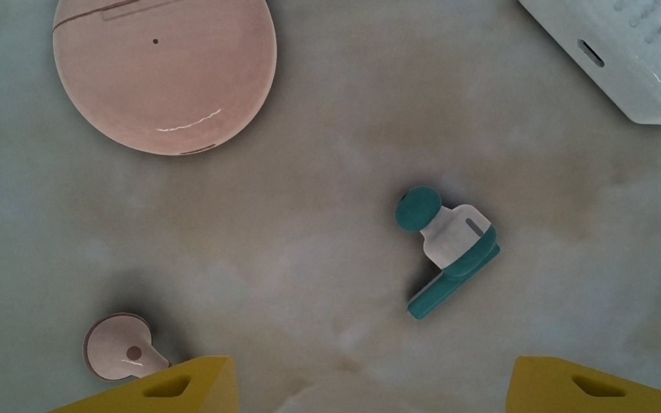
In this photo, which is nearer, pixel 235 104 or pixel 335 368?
pixel 235 104

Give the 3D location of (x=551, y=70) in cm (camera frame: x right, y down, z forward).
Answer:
(5.8, -3.6, 13.5)

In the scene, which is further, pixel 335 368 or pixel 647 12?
pixel 335 368

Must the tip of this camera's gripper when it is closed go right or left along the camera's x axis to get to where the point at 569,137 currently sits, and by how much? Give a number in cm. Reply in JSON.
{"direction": "right", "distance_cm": 5.6}

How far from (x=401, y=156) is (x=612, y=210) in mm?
58

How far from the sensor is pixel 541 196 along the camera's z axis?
13.6 cm

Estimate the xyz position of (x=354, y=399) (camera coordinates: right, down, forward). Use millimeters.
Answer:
(6, 51, 137)

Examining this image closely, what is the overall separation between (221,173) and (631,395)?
4.00 inches

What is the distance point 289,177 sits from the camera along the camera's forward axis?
0.444ft

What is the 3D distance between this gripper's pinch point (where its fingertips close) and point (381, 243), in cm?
5.4

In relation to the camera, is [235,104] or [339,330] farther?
[339,330]

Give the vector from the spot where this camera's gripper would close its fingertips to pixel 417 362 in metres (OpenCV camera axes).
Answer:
(0.016, 0.012, 0.051)

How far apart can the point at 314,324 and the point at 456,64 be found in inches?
3.07

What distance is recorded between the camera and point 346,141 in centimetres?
13.5

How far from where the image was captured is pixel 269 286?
0.14 meters

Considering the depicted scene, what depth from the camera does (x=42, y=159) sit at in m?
0.14

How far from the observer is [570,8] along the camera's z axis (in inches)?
4.62

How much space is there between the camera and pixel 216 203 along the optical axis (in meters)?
0.14

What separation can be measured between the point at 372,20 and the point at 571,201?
71 mm

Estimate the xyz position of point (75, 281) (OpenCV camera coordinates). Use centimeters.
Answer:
(-6.7, 2.0, 13.6)

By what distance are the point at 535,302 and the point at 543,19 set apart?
73 mm

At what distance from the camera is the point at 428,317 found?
0.14 m

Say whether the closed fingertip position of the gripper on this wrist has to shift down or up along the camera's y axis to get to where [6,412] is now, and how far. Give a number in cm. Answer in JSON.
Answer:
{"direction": "down", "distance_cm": 2.5}

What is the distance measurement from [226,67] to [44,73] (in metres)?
0.06

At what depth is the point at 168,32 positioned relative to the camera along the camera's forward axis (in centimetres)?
11.2
